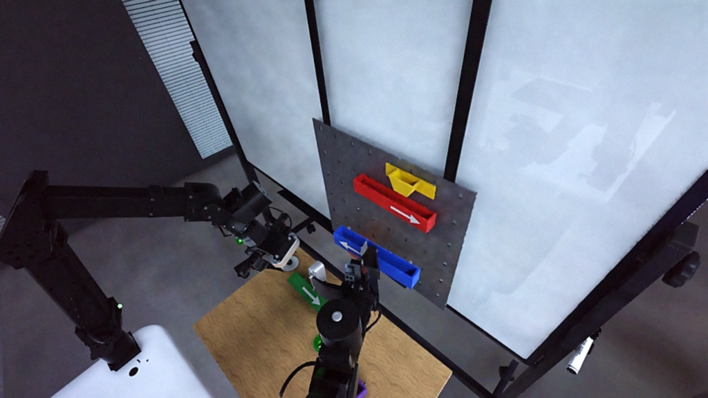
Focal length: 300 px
distant one of the red chute near (370, 186), pixel (294, 296) ... Pixel (294, 296).
measured depth of the yellow hopper near (399, 184) ... 0.547 meters.
the blue chute near (411, 276) depth (from camera) ... 0.544 meters.
